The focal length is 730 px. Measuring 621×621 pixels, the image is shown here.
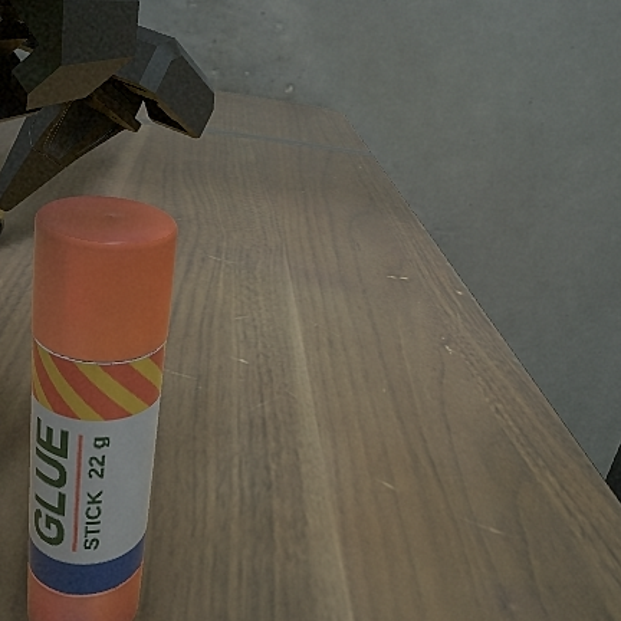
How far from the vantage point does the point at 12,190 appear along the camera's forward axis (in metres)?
0.35

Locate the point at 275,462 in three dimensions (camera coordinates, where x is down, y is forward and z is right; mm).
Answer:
(52, 251, -12)

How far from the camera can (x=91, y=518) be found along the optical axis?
6.17 inches

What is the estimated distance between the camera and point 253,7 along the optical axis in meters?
0.86

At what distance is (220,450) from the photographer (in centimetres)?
25.1

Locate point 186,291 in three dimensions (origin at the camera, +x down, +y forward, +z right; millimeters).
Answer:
(-10, 361, -62)

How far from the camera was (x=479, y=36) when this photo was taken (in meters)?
0.89

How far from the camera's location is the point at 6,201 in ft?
1.15

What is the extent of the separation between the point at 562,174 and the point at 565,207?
48 millimetres

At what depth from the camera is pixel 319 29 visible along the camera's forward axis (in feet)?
2.87

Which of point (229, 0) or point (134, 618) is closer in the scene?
point (134, 618)

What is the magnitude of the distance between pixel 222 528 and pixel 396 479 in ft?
0.22

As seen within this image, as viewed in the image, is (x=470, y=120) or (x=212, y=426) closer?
(x=212, y=426)

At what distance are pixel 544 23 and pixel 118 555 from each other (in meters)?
0.90

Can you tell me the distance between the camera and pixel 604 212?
3.319 feet

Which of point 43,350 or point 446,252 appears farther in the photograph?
point 446,252

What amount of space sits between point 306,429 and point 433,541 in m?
0.07
